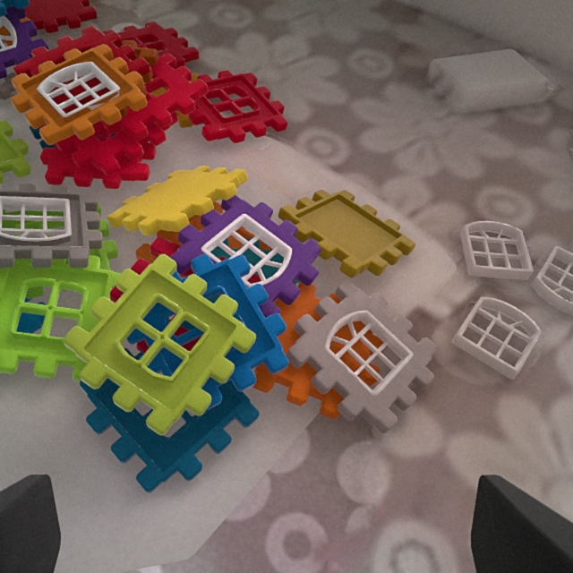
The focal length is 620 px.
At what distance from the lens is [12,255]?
24.7cm

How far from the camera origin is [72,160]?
0.30m

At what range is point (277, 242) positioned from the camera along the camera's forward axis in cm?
27.0

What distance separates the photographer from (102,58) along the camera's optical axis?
0.30 metres

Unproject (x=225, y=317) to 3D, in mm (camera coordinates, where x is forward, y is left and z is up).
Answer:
(231, 23, -12)

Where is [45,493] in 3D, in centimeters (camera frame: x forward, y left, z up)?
(9.3, 3.6, -3.1)

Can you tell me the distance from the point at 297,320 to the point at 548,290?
0.12 metres

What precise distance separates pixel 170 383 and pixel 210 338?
0.02 metres

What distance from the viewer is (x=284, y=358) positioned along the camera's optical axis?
0.765 feet

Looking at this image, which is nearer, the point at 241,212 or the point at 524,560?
the point at 524,560

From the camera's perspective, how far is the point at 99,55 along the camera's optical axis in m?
0.30

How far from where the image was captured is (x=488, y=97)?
1.239 ft

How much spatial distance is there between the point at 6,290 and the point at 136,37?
0.666ft

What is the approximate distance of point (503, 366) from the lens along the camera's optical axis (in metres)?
0.26

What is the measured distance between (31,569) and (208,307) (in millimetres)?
148

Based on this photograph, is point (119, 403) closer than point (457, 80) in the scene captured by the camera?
Yes

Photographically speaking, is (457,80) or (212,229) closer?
(212,229)
